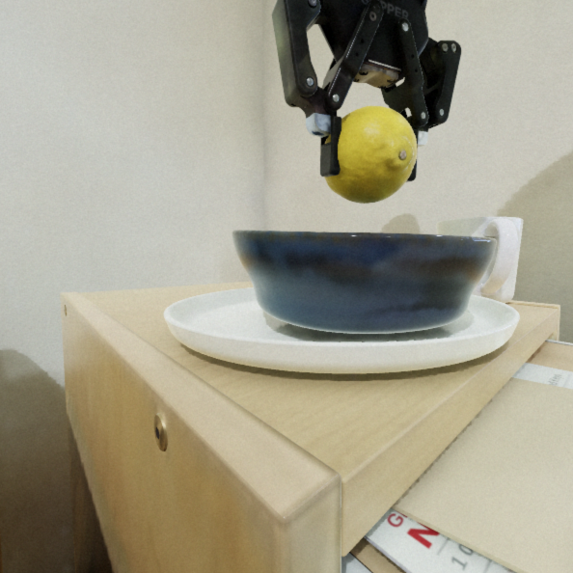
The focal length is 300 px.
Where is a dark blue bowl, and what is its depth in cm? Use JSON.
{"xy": [379, 286], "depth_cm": 14.6}
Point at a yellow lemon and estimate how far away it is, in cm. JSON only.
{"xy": [380, 136], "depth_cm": 19.0}
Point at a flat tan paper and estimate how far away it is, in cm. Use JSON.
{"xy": [568, 490], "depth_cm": 10.7}
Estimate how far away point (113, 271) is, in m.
0.649
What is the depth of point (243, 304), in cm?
31.0
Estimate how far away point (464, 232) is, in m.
0.325
